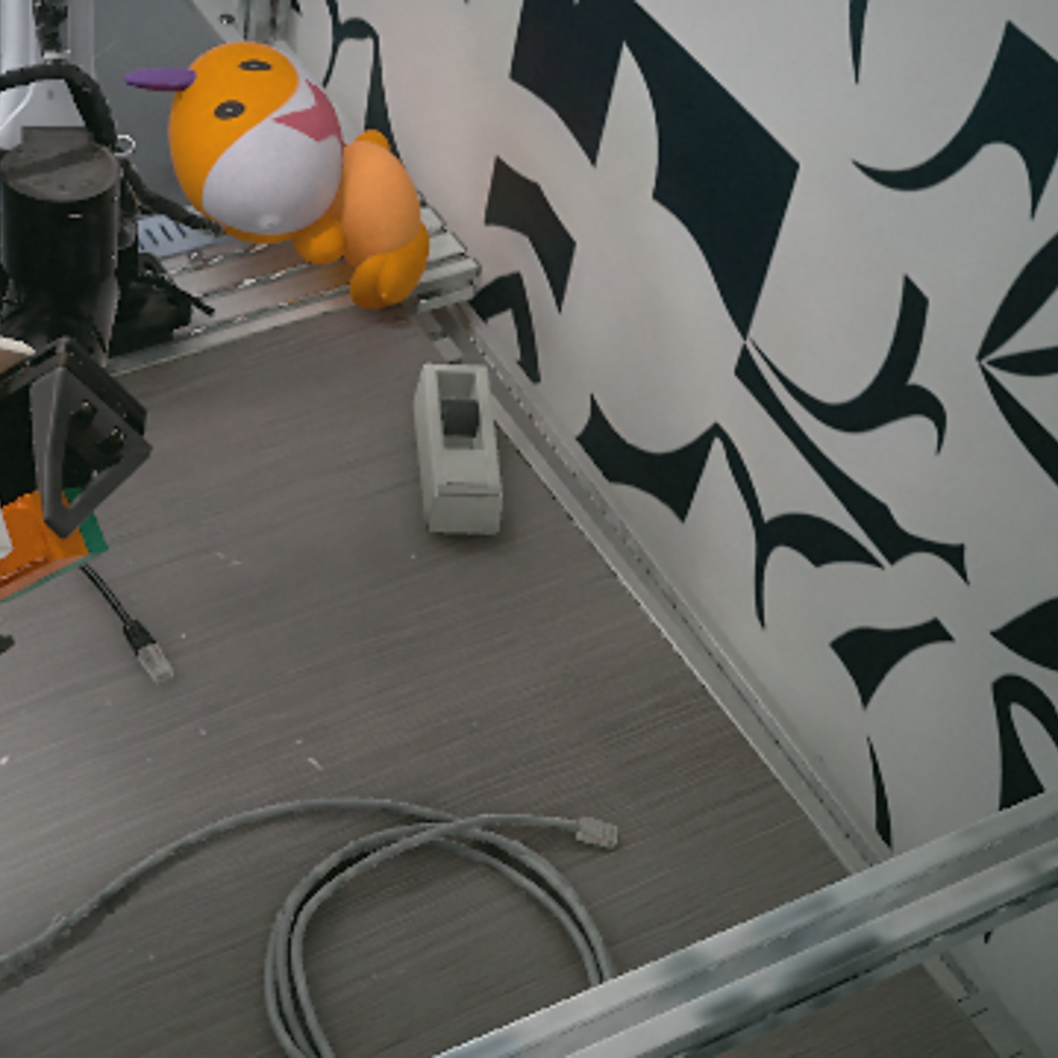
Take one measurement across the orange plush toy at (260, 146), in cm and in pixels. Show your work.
True size ~ 22.7 cm
Edge pixels: (168, 67), (417, 282)
Size in pixels = sqrt((417 - 168)**2 + (282 - 67)**2) = 329 px
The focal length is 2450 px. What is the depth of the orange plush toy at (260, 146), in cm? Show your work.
Distance = focal length * true size / size in pixels = 2450 * 22.7 / 329 = 169.0 cm
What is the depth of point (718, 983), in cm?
86.3
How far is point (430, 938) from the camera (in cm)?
133.9
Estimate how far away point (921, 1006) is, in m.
1.337
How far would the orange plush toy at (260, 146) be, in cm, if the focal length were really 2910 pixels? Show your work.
Distance = focal length * true size / size in pixels = 2910 * 22.7 / 329 = 200.8 cm
